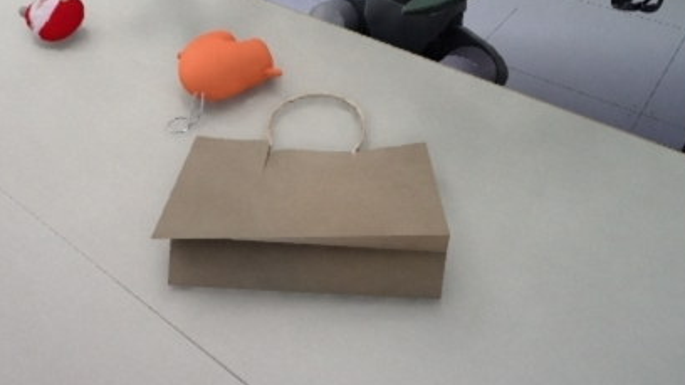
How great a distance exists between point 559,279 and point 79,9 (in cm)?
59.5

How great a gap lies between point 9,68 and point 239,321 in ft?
1.486

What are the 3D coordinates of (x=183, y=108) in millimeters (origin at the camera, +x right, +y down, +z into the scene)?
(-168, -88, 533)

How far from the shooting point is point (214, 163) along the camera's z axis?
432mm

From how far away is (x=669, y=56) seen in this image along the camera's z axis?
1.972 meters

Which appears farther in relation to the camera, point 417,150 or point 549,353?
point 417,150

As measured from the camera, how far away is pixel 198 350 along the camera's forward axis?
1.148ft

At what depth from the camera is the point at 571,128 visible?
0.514 m

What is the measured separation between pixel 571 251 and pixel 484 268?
0.240ft

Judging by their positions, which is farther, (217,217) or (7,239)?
(7,239)

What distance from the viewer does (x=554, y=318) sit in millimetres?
373

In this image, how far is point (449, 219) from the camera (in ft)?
1.428

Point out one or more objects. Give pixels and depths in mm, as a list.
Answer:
- brown paper bag (360, 234): 344 mm
- orange plush toy (224, 68): 509 mm

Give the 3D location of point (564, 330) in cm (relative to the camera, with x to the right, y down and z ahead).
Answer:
(15.8, 9.9, 36.7)

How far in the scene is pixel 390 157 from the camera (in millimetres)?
446

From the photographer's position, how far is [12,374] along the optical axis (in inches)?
13.17

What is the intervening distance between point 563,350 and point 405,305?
11.1 centimetres

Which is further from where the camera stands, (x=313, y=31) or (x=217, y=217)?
(x=313, y=31)
